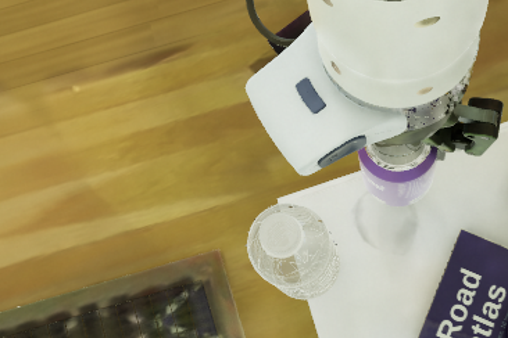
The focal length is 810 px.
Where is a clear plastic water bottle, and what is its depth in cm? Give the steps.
Location: (312, 281)
Endpoints: (266, 279), (324, 221)
Size in the image = sqrt((324 - 266)^2 + (279 - 221)^2) = 82 px
Physical size: about 6.1 cm
Depth = focal length * physical size / size in the image = 810 * 6.1 / 82 = 60.3 cm
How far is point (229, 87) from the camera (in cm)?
152.3
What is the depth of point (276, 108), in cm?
45.2
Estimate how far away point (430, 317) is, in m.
0.712
